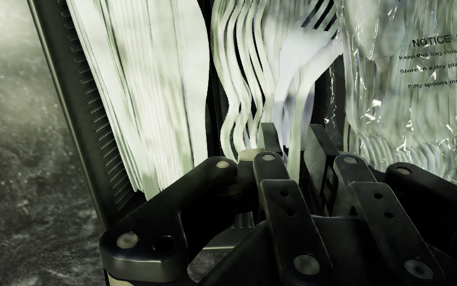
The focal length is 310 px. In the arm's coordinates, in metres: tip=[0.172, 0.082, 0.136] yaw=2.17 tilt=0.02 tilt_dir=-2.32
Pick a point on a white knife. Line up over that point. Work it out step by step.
White knife: at (193, 52)
Going straight down, the gripper lands at: (280, 113)
Error right in the picture ≈ -0.059 m
Error up in the picture ≈ 0.036 m
Picture right, in the arm's axes = (cos(yaw), sin(yaw)) = (cos(2.17), sin(2.17)) = (-0.564, 0.826)
Picture up, in the arm's axes = (-sin(yaw), cos(yaw)) = (-0.826, -0.564)
Move = error right · picture right + error up · picture up = -0.059 · (-0.564, 0.826) + 0.036 · (-0.826, -0.564) = (0.004, -0.069) m
Goal = tip + move = (0.172, 0.082) + (0.004, -0.069) = (0.176, 0.013) m
Distance to move = √(0.004² + (-0.069)²) = 0.069 m
Lined up to begin with (within 0.02 m)? 0.069 ≥ 0.02, so no
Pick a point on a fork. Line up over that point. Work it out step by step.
Fork: at (310, 42)
Going straight down, the gripper lands at: (280, 113)
Error right in the picture ≈ 0.015 m
Error up in the picture ≈ 0.044 m
Picture right, in the arm's axes = (cos(yaw), sin(yaw)) = (cos(2.17), sin(2.17)) = (-0.564, 0.826)
Picture up, in the arm's axes = (-sin(yaw), cos(yaw)) = (-0.826, -0.564)
Move = error right · picture right + error up · picture up = 0.015 · (-0.564, 0.826) + 0.044 · (-0.826, -0.564) = (-0.045, -0.012) m
Goal = tip + move = (0.172, 0.082) + (-0.045, -0.012) = (0.127, 0.070) m
Distance to move = √((-0.045)² + (-0.012)²) = 0.047 m
Lined up to begin with (within 0.02 m)? 0.047 ≥ 0.02, so no
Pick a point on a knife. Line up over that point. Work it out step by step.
Knife: at (166, 74)
Going straight down, the gripper lands at: (280, 113)
Error right in the picture ≈ -0.077 m
Error up in the picture ≈ 0.021 m
Picture right, in the arm's axes = (cos(yaw), sin(yaw)) = (cos(2.17), sin(2.17)) = (-0.564, 0.826)
Picture up, in the arm's axes = (-sin(yaw), cos(yaw)) = (-0.826, -0.564)
Move = error right · picture right + error up · picture up = -0.077 · (-0.564, 0.826) + 0.021 · (-0.826, -0.564) = (0.026, -0.075) m
Goal = tip + move = (0.172, 0.082) + (0.026, -0.075) = (0.198, 0.007) m
Distance to move = √(0.026² + (-0.075)²) = 0.079 m
Lined up to begin with (within 0.02 m)? 0.079 ≥ 0.02, so no
